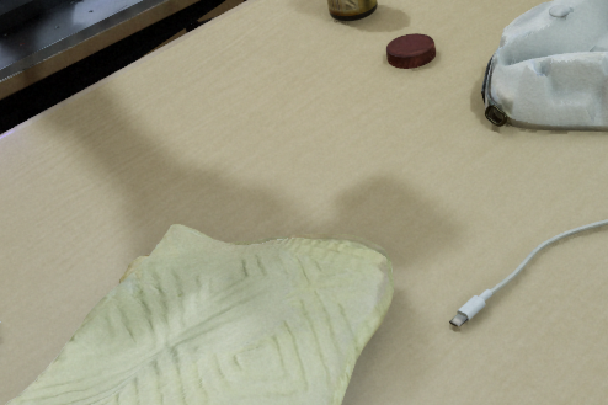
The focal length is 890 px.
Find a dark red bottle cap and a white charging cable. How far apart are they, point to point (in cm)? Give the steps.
Dark red bottle cap: at (411, 51), depth ≈ 72.0 cm
White charging cable: at (457, 320), depth ≈ 48.2 cm
Gap across the image ≈ 18.3 cm
Depth gap = 72.0 - 48.2 = 23.8 cm
Distance = √(gap across the image² + depth gap²) = √(18.3² + 23.8²) = 30.0 cm
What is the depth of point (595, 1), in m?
0.640
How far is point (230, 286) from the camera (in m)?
0.485
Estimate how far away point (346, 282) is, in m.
0.475
